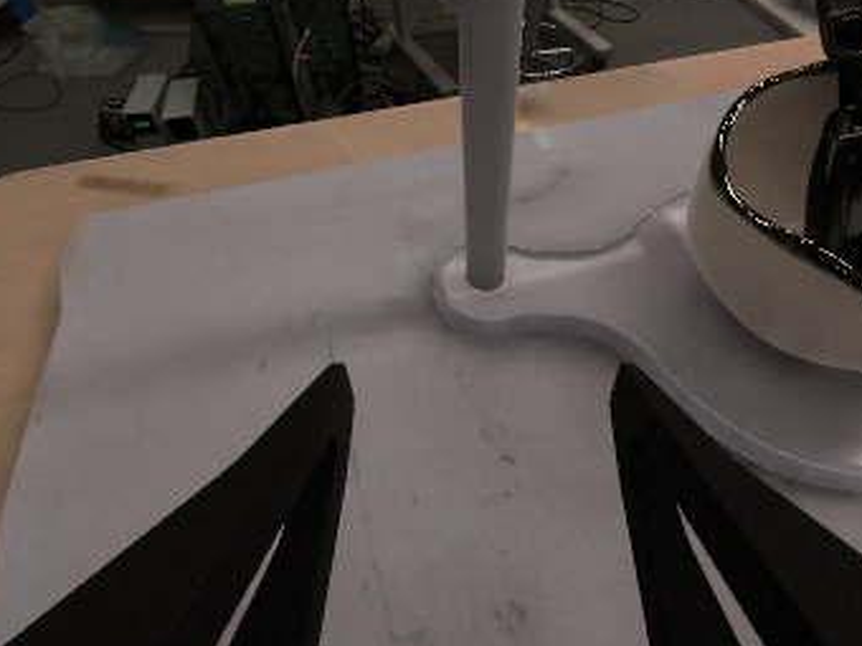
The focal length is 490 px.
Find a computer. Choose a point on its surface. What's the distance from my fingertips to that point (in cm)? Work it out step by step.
Where the fingertips would meet: at (482, 385), depth ≈ 10.7 cm
Computer: at (254, 87), depth ≈ 123.6 cm
Ahead = object depth - fingertip depth = 123.6 - 10.7 = 112.9 cm
Right of the fingertips ≈ -56.1 cm
Down from the fingertips ≈ -57.5 cm
Straight-line distance = sqrt(ahead^2 + right^2 + down^2) = sqrt(112.9^2 + (-56.1)^2 + (-57.5)^2) = 138.6 cm
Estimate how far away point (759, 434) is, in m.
0.19
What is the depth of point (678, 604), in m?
0.09
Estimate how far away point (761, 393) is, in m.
0.20
